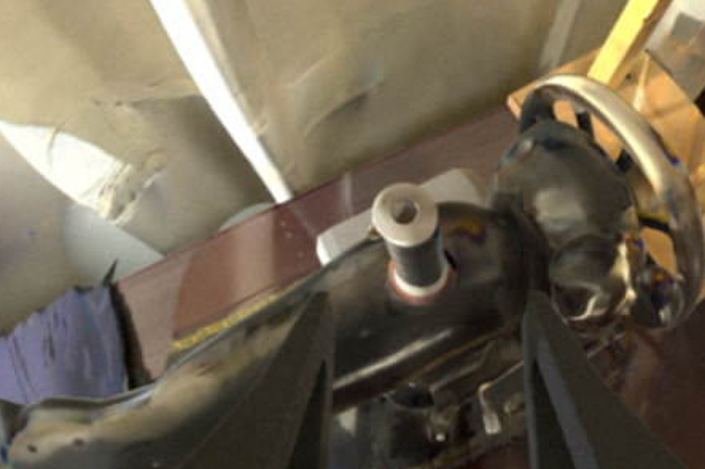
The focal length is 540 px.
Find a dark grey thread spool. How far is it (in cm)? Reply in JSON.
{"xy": [409, 229], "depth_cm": 14.7}
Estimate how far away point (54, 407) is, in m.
0.199
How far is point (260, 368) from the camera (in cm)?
20.3
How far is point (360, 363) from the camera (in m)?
0.206
